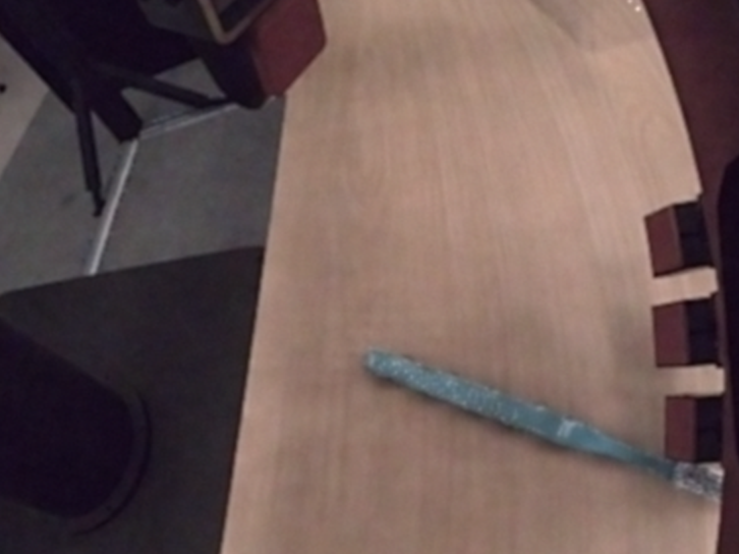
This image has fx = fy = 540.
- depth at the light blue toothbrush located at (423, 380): 0.25 m
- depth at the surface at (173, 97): 1.47 m
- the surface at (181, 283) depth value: 0.64 m
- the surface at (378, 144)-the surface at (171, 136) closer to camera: the surface at (378, 144)
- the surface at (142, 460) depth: 0.50 m
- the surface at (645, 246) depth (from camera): 0.27 m
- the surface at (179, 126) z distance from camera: 1.56 m
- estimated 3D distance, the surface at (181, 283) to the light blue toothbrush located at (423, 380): 0.47 m
